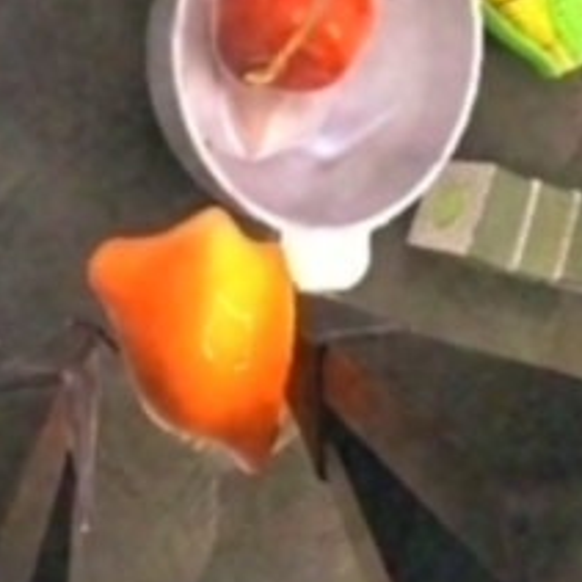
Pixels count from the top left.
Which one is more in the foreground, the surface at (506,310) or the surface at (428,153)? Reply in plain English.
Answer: The closer one is the surface at (428,153).
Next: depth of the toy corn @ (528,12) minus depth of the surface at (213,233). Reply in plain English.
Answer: The gap is 9.7 inches.
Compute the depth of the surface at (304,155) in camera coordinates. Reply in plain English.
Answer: Approximately 14.4 inches.
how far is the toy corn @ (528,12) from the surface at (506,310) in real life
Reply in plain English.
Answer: roughly 5.1 inches
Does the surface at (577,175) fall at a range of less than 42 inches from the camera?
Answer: Yep
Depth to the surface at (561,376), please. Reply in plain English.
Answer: About 4.0 inches.
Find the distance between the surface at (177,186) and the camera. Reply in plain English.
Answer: About 13.7 inches from the camera.
